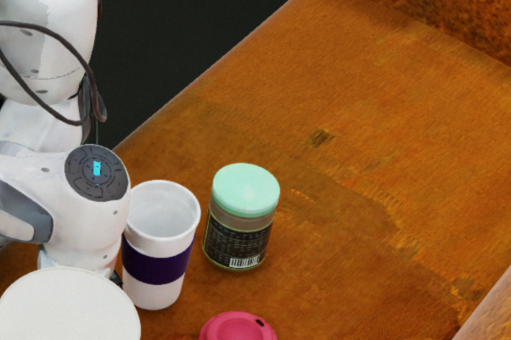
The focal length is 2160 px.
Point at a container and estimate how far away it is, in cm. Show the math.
Location: (224, 235)
Opposite edges: (203, 228), (268, 241)
Apparent span = √((268 - 203)² + (241 - 228)²) = 66 px
True span ≈ 8.2 cm
Distance = focal length · true span / apparent span = 2160 · 8.2 / 66 = 268.4 cm
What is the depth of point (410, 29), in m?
3.03
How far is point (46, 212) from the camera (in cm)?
228.9
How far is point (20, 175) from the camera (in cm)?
228.3
